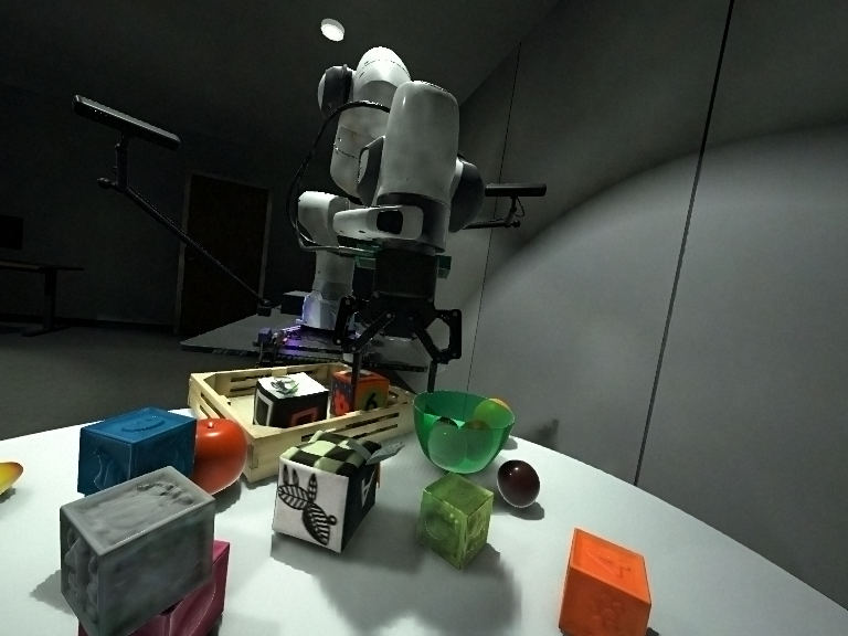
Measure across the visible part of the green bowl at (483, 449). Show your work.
True span: about 12.9 cm
Edges: (414, 423), (506, 441)
Apparent span = sqrt((506 - 414)^2 + (441 - 423)^2) = 94 px
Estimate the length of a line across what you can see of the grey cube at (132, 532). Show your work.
True span: about 7.5 cm
Edges: (115, 486), (162, 611)
Apparent span = sqrt((162 - 115)^2 + (611 - 486)^2) = 134 px
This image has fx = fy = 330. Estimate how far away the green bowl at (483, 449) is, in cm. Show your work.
Distance from the camera = focal length * true span / apparent span = 330 * 12.9 / 94 = 45.3 cm
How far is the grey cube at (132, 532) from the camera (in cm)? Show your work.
Distance from the camera = focal length * true span / apparent span = 330 * 7.5 / 134 = 18.5 cm
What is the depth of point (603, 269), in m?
1.36
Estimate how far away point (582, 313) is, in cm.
143.5
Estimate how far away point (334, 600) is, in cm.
26.1
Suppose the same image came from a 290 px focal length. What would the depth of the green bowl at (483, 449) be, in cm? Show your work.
Distance from the camera = focal length * true span / apparent span = 290 * 12.9 / 94 = 39.8 cm
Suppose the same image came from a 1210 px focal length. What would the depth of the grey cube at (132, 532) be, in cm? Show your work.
Distance from the camera = focal length * true span / apparent span = 1210 * 7.5 / 134 = 67.7 cm
